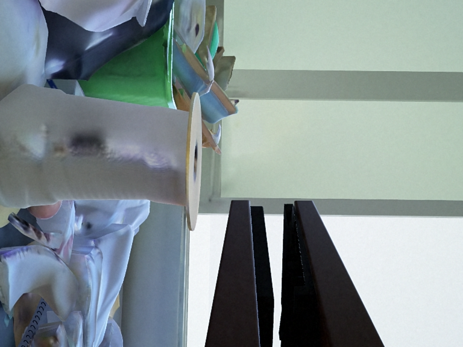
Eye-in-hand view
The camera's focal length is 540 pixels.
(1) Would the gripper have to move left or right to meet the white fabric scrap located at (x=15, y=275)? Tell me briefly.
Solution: That's left.
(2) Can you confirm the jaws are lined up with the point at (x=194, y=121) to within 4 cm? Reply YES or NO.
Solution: NO
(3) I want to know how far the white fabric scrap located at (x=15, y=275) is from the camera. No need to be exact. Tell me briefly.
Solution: Looks like 43 cm.
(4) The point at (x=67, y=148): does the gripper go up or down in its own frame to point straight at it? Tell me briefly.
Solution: Move down.
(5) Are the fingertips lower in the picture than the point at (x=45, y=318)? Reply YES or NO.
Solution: NO.
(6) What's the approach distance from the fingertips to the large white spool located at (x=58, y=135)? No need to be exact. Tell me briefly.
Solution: That'd be 28 cm.
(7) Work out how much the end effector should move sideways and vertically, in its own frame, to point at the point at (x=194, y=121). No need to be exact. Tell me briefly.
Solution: It's 4 cm left and 6 cm down.
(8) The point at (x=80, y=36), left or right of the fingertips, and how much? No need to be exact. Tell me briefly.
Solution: From here, 15 cm left.
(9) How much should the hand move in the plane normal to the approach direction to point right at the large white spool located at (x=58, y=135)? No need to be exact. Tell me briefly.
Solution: Shift 14 cm left and 7 cm down.
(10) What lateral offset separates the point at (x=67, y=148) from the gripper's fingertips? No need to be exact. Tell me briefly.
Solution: Roughly 13 cm left for the point at (x=67, y=148).
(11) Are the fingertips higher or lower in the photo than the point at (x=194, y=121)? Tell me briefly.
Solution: The fingertips are lower in the photo.
